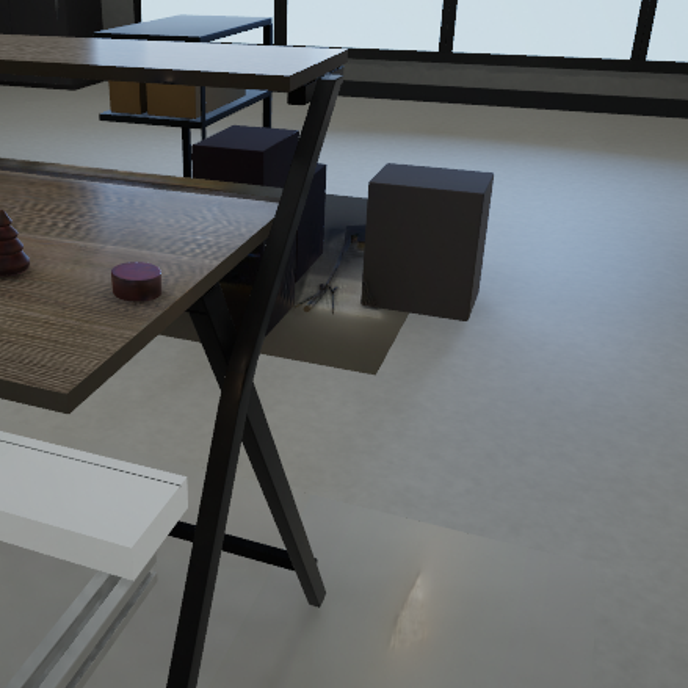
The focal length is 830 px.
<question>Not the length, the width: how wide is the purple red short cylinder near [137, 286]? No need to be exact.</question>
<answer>0.04 metres.</answer>
